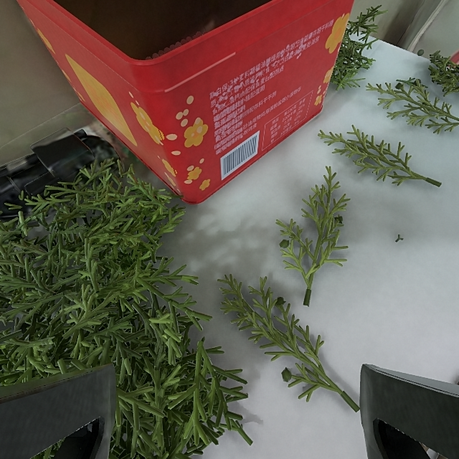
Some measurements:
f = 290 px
What is the remaining forward travel for the fingers to reach the bushy green sprig at x=20, y=267?
A. 10.5 cm
B. 15.1 cm
A. 10.5 cm
Please report the left/right offset of the point at x=38, y=203 from the gripper.
A. 14.3 cm left
B. 14.3 cm right
A. 14.3 cm left
left or right of the gripper, the bushy green sprig at x=20, y=267?
A. right
B. left
B. left
What is the current distance between the fingertips and the green sprig at x=325, y=257?
A. 20.8 cm
B. 29.4 cm
C. 14.7 cm
D. 10.4 cm
C. 14.7 cm
Should you shift left or right to be lined up with the point at x=19, y=184?
A. right
B. left
B. left
